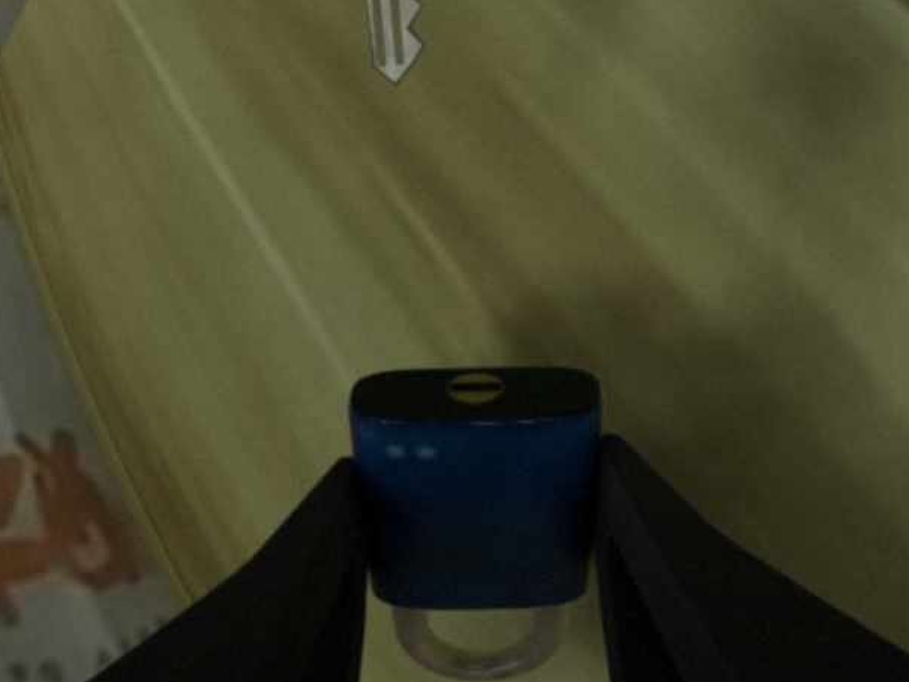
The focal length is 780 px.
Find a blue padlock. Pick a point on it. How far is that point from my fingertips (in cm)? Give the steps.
Where the fingertips would meet: at (478, 477), depth ≈ 11.2 cm
Blue padlock: at (492, 448), depth ≈ 9.8 cm
Forward = object depth - fingertip depth = 9.8 - 11.2 = -1.4 cm
Right of the fingertips ≈ 0.1 cm
Down from the fingertips ≈ -0.8 cm
Straight-line distance = sqrt(forward^2 + right^2 + down^2) = sqrt((-1.4)^2 + 0.1^2 + (-0.8)^2) = 1.6 cm
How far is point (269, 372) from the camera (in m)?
0.21
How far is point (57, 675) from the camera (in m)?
0.19
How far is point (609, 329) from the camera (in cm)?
16.3
